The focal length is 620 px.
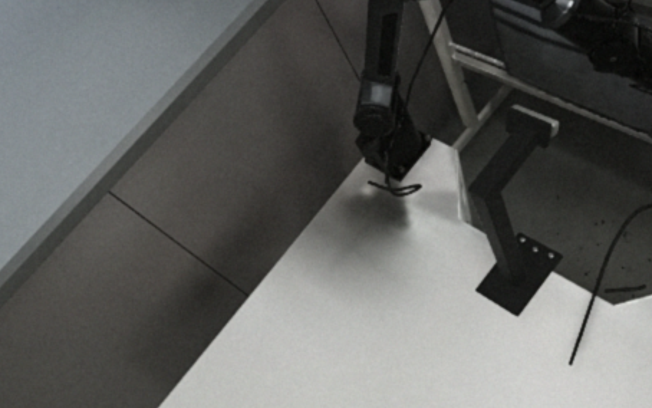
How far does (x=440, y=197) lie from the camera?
3.207 feet

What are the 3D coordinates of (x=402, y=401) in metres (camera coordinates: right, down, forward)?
(0.107, 0.275, 0.836)

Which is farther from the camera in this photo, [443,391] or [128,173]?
[128,173]

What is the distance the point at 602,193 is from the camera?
1.62 metres

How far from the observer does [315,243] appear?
1037mm

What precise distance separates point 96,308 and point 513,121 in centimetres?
102.9

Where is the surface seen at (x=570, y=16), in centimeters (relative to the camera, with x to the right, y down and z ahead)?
(28.4, -21.6, 71.8)

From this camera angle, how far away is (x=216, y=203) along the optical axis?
4.794ft

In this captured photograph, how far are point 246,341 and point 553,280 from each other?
489mm

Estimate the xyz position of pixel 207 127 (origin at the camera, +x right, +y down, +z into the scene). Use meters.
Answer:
(-0.249, -0.160, 1.355)

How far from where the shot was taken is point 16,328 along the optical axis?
1260 mm

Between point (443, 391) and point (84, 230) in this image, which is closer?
point (443, 391)

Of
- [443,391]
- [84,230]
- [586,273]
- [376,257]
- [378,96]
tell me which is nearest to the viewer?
[443,391]

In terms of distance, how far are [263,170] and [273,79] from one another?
221 millimetres

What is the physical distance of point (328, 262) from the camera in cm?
100.7

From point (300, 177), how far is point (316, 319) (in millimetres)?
697

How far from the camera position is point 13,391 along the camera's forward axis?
1.32 metres

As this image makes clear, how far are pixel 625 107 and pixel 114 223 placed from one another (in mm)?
1056

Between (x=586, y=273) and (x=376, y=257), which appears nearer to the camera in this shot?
(x=376, y=257)

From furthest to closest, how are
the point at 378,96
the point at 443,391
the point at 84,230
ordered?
the point at 84,230
the point at 378,96
the point at 443,391

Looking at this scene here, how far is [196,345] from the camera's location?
64.00 inches

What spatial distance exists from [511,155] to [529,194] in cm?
110.1

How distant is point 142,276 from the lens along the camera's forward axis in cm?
141.3
